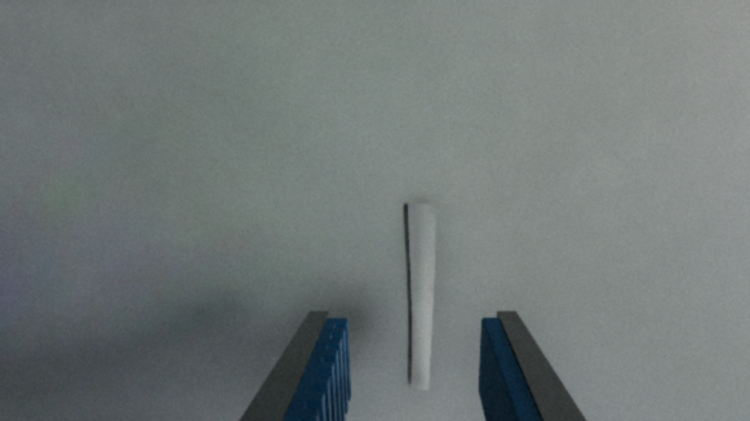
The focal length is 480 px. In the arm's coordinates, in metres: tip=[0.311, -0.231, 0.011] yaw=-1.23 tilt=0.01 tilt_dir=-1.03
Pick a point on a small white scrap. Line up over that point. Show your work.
Small white scrap: at (418, 218)
Spot straight below the gripper: (412, 298)
Offset right in the picture ≈ 0.001 m
Offset up in the picture ≈ 0.020 m
Picture right, in the arm's axes = (cos(yaw), sin(yaw)) = (cos(-1.23), sin(-1.23)) = (0.334, -0.942)
Picture up, in the arm's axes = (-sin(yaw), cos(yaw)) = (0.942, 0.334)
Move = offset right × picture right + offset up × picture up = 0.001 × (0.334, -0.942) + 0.020 × (0.942, 0.334) = (0.019, 0.006) m
Goal = tip + move = (0.311, -0.231) + (0.019, 0.006) = (0.330, -0.225) m
Length of the move = √(0.019² + 0.006²) = 0.01992 m
Lined up already (within 0.02 m)? 0.01992 < 0.02, so yes
